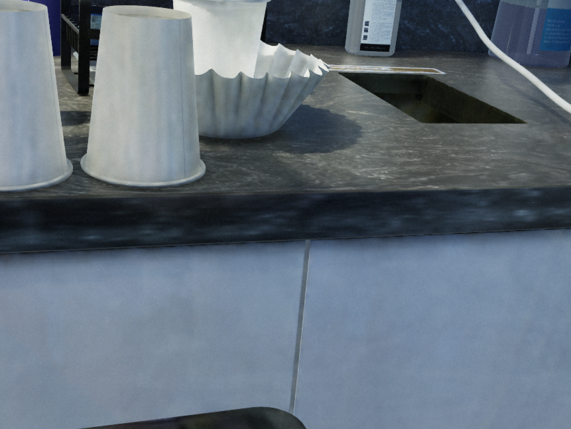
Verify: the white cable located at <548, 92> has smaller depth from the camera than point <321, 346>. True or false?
False.

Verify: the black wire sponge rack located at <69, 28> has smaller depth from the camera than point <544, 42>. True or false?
True.

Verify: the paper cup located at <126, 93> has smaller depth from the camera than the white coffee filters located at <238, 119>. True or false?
True.

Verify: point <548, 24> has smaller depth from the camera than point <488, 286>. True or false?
False.

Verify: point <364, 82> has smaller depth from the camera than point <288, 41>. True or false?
True.

